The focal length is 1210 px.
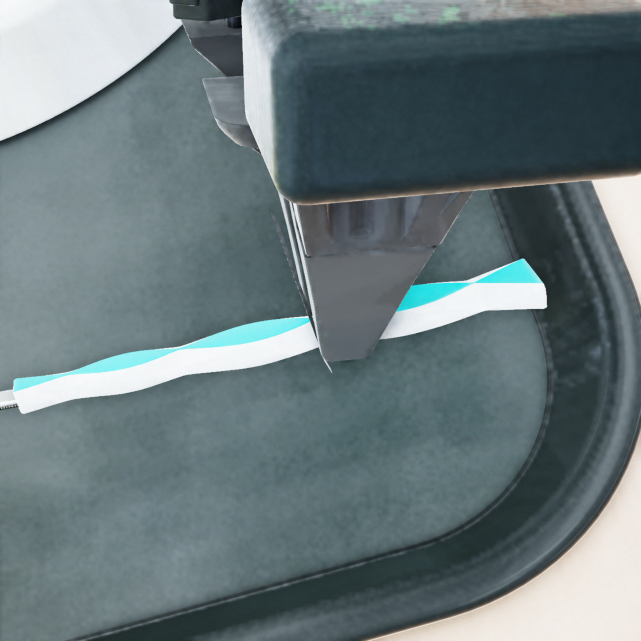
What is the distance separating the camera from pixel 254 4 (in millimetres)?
171

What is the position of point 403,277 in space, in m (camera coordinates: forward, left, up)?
(0.256, -0.018, 0.009)

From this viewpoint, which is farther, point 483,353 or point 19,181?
point 19,181

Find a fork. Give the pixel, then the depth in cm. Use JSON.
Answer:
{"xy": [119, 377], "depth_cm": 26.9}

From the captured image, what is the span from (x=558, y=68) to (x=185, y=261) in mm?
183

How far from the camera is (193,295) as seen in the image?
324mm

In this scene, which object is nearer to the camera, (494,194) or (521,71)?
(521,71)

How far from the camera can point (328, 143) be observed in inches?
6.22

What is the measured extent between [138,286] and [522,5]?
0.182 metres

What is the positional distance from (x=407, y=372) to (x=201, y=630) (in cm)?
8.4

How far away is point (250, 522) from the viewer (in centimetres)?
29.8

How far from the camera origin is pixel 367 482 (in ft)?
0.983

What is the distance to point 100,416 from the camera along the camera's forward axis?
1.022ft

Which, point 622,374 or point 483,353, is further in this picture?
point 483,353

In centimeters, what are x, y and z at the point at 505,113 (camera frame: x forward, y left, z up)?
(16.1, -2.5, 2.8)

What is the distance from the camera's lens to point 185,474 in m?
0.304

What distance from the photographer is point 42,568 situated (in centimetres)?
29.6

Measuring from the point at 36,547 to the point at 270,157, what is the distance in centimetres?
16.8
